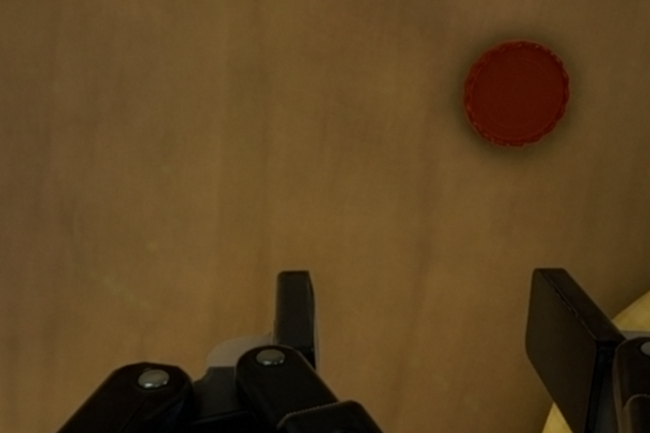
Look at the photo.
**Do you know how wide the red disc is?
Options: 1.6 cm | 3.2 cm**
3.2 cm

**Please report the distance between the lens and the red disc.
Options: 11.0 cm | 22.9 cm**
22.9 cm

